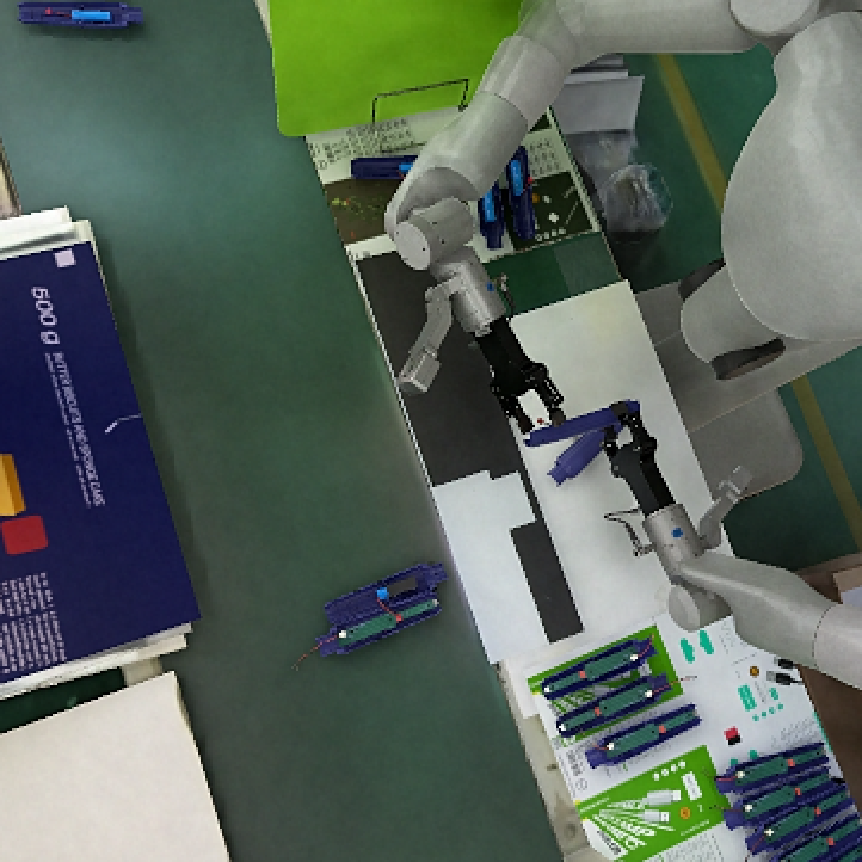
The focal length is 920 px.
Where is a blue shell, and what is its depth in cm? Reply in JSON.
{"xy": [762, 839], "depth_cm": 122.8}
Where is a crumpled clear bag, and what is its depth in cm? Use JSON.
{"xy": [643, 199], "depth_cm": 211.7}
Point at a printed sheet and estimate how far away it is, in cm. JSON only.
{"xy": [648, 829], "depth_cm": 122.5}
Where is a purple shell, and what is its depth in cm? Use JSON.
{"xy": [595, 416], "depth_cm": 117.2}
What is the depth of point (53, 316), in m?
1.198
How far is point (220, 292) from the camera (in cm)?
128.9
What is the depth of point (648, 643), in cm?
127.2
